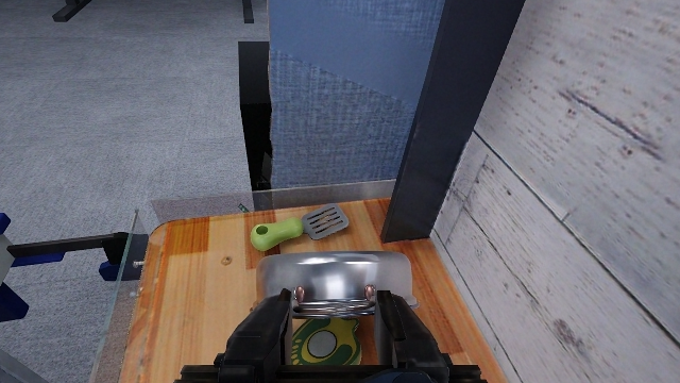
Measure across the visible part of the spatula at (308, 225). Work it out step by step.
Actual size ≈ 9.1 cm
Edges: (251, 243), (345, 215)
Size in pixels = √((345 - 251)² + (243 - 215)²) = 98 px
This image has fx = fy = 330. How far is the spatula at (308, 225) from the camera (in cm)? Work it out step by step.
Depth = focal length × actual size / size in pixels = 330 × 9.1 / 98 = 30.6 cm
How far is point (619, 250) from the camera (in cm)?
14.7
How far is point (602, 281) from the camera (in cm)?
15.6
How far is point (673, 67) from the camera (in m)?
0.122
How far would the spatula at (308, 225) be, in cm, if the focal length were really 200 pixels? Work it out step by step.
Depth = focal length × actual size / size in pixels = 200 × 9.1 / 98 = 18.6 cm
